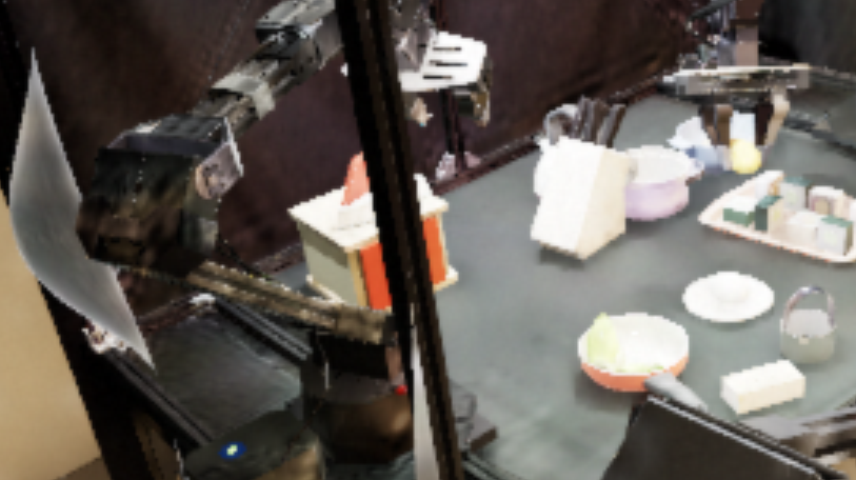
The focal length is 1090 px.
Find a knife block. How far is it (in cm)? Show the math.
Position in the image: (566, 210)
Endpoints: (570, 255), (603, 145)
Apparent size = √((603 - 570)² + (255 - 145)²) = 115 px
True size ≈ 14.1 cm
Distance = focal length · true size / apparent size = 1090 · 14.1 / 115 = 133.6 cm
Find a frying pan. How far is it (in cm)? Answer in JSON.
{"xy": [639, 339], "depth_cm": 121.5}
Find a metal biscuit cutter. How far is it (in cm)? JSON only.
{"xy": [797, 320], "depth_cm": 118.3}
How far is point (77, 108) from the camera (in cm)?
125.4
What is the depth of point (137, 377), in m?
1.29
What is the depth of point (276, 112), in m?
1.42
